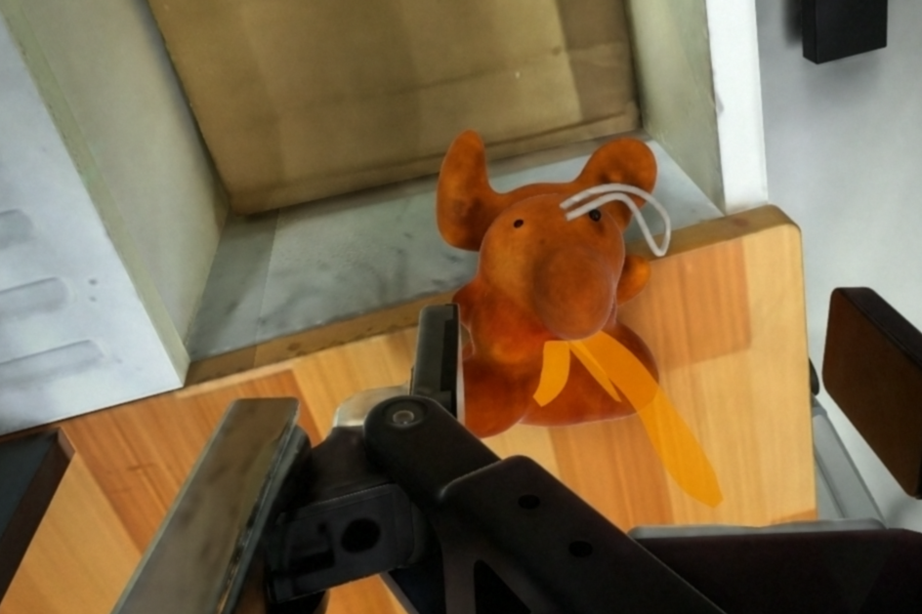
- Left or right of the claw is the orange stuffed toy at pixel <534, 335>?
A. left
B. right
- A
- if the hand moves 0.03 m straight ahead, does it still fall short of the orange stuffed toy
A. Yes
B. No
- B
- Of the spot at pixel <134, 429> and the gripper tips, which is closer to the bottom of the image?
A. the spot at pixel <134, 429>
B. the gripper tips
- A
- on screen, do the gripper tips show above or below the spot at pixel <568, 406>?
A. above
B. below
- A
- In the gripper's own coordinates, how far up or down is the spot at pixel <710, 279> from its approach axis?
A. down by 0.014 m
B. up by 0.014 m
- A
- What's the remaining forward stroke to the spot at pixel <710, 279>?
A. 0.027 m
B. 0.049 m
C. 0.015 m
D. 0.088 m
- B
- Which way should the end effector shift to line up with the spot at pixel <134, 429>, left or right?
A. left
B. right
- A
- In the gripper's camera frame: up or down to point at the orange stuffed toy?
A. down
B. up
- A
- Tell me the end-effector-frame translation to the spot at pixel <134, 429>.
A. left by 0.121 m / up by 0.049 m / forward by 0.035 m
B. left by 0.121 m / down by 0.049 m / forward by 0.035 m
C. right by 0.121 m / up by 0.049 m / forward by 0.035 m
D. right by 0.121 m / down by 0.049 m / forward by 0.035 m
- B
